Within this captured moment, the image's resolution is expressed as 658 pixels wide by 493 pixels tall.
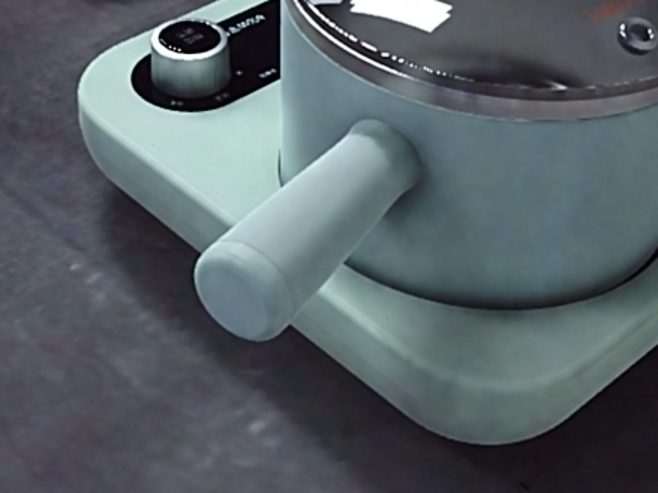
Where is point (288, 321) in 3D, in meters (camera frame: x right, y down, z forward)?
(-0.012, 0.022, 0.356)

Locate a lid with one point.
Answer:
[571,9]

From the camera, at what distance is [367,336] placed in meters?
0.428

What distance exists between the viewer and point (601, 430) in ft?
1.539

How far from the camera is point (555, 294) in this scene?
43.8 centimetres

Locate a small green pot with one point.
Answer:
(466, 182)

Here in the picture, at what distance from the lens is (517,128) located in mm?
384

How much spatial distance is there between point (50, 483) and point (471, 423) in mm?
150

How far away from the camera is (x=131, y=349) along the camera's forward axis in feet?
1.598

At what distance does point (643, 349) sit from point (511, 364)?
0.063 meters

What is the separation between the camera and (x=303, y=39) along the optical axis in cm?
41.3

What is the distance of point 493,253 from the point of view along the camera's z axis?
420mm

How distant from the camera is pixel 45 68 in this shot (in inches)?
24.80

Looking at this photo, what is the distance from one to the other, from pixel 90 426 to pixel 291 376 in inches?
3.12

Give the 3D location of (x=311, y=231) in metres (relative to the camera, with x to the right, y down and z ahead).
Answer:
(-0.005, -0.004, 0.361)

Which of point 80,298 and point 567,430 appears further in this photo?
point 80,298

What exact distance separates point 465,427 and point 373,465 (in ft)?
0.148
